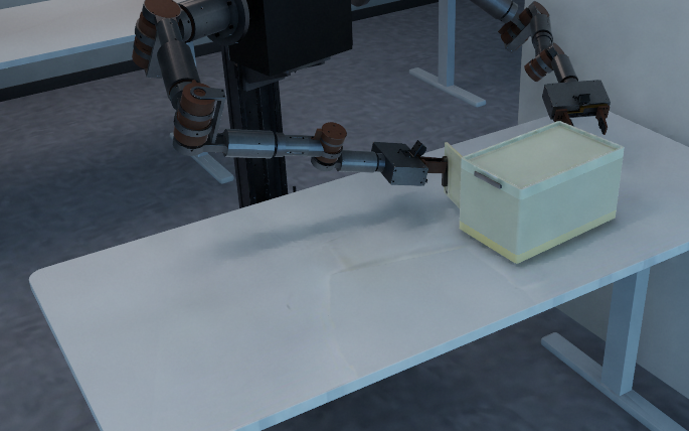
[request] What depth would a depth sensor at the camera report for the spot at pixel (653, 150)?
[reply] 235 cm
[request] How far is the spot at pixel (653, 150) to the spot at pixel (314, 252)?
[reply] 99 cm
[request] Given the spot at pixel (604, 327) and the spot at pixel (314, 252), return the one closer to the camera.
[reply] the spot at pixel (314, 252)
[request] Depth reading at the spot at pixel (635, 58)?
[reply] 248 cm
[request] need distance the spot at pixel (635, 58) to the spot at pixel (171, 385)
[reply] 160 cm
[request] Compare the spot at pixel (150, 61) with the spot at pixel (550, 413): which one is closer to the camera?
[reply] the spot at pixel (150, 61)
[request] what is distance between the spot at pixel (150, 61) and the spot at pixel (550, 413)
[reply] 154 cm
